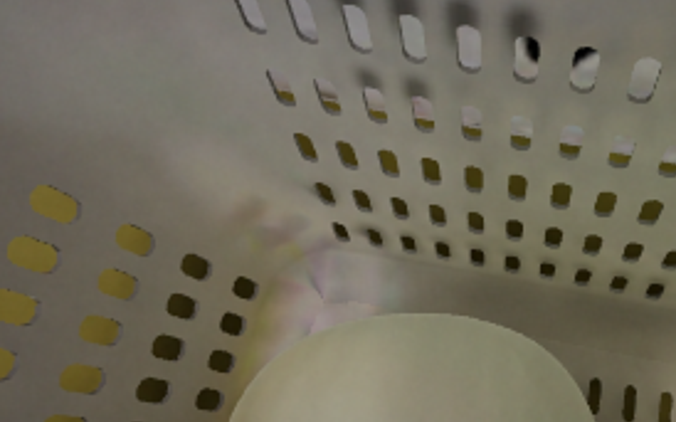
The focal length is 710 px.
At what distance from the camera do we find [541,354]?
110 mm

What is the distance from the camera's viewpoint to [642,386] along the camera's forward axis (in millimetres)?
145

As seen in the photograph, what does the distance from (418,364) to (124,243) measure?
0.347 ft

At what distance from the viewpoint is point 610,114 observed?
0.295 feet

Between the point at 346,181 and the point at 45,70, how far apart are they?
0.052 meters

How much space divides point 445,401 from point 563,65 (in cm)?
4.7

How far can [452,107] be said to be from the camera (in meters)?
0.100

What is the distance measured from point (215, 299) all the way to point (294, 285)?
0.075 feet

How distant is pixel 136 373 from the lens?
130 mm

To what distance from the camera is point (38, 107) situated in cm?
10.5

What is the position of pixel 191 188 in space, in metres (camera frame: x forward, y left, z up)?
(0.132, 0.026, 0.004)

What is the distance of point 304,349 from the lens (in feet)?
0.361

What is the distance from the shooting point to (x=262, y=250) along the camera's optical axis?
155 millimetres

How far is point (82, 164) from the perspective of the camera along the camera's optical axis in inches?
4.47

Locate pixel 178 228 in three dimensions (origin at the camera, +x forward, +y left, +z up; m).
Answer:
(0.134, 0.028, -0.003)

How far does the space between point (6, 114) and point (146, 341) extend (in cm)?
4.8

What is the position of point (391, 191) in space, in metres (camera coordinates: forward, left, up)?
(0.130, -0.010, 0.004)
